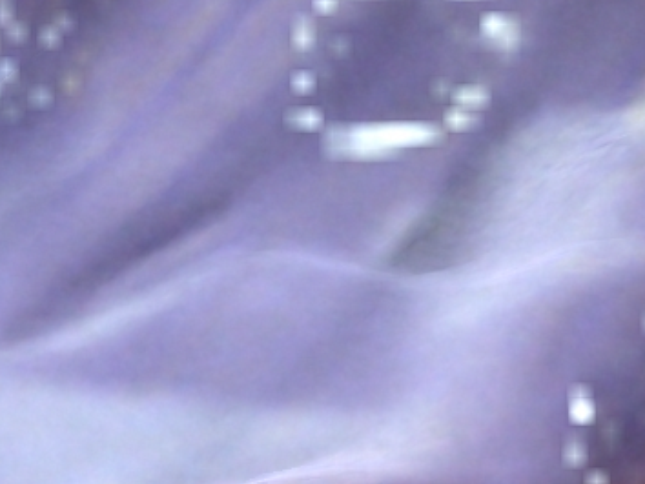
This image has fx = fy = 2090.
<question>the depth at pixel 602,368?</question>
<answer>19.9 centimetres</answer>
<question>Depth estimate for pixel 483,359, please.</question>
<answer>20.4 centimetres</answer>
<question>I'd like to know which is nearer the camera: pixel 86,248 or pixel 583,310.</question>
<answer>pixel 583,310</answer>
